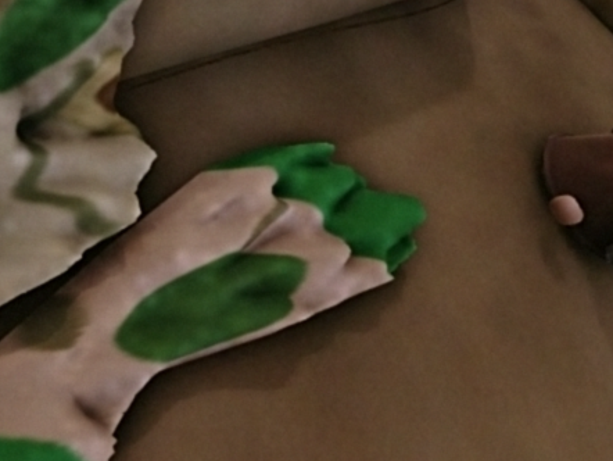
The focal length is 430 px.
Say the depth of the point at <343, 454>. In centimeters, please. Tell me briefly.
I'd estimate 17.7 cm.
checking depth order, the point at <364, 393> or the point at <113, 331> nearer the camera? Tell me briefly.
the point at <113, 331>
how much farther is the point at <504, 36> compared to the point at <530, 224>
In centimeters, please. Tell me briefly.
Roughly 5.1 cm.
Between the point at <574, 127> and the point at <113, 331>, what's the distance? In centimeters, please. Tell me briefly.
Approximately 31.4 cm.
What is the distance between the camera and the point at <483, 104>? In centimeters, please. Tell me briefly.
The camera is 27.4 cm from the point at <483, 104>.
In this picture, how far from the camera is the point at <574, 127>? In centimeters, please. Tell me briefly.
Looks like 31.1 cm.
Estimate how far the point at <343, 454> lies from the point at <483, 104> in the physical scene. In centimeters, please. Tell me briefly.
approx 20.7 cm
